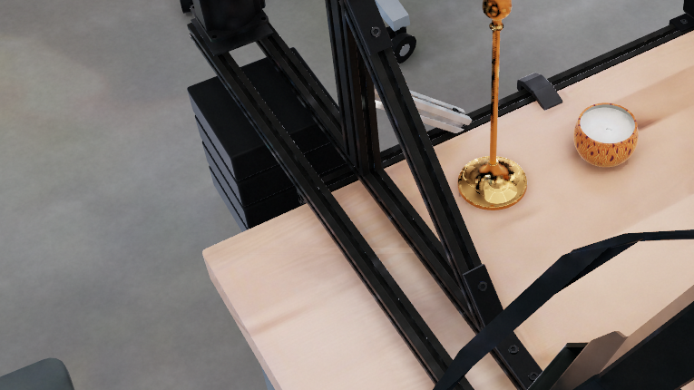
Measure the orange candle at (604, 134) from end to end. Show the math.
Physical size ≈ 6.2 cm
Edge pixels: (573, 134), (638, 134)
Apparent size = 638 - 573 = 65 px
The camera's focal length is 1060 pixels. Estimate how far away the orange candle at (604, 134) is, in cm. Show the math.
Distance = focal length · physical size / apparent size = 1060 · 6.2 / 65 = 101.1 cm
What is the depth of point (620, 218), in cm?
99.6
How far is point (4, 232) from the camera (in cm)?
206.2
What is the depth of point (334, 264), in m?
0.96
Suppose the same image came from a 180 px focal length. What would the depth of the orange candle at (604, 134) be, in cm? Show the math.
Distance = focal length · physical size / apparent size = 180 · 6.2 / 65 = 17.2 cm
